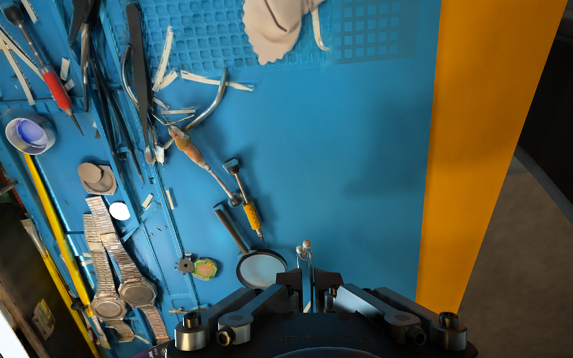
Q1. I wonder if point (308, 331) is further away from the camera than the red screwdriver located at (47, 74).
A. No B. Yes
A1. A

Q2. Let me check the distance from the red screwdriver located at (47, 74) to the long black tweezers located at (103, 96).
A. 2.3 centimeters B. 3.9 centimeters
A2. B

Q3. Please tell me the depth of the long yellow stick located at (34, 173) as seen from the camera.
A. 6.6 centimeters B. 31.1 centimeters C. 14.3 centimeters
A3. B

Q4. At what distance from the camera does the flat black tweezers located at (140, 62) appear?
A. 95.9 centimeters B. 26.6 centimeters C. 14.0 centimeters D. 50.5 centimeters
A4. B

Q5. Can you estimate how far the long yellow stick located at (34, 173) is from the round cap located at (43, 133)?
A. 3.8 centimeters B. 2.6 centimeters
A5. A

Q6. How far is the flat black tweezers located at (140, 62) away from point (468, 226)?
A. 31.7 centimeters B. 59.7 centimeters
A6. A

